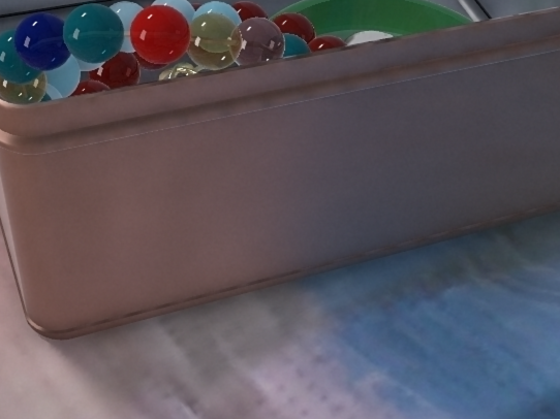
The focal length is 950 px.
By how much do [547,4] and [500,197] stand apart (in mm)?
63

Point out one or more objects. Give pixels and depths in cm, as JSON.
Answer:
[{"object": "multicolor bead bracelet", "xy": [104, 27], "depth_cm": 14.8}]

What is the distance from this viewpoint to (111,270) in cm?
18.7

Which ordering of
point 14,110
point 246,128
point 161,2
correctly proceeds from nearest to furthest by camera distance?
point 14,110 < point 246,128 < point 161,2

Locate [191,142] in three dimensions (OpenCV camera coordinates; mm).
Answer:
(-16, -12, 168)

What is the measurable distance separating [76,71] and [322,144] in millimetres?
71

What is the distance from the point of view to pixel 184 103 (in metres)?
0.160

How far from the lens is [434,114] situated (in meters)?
0.188

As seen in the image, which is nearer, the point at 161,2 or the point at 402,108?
the point at 402,108

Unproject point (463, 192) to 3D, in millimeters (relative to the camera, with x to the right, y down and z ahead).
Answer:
(41, -4, 214)

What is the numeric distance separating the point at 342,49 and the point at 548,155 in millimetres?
72

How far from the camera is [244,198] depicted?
0.609ft

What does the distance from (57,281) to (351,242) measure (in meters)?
0.066

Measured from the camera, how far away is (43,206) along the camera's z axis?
0.545 ft

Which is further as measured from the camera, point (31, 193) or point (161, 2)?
point (161, 2)

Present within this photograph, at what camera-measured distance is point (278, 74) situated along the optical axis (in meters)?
0.163

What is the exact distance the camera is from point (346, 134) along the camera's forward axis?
18.3 centimetres

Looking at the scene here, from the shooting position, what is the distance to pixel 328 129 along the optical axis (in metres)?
0.179
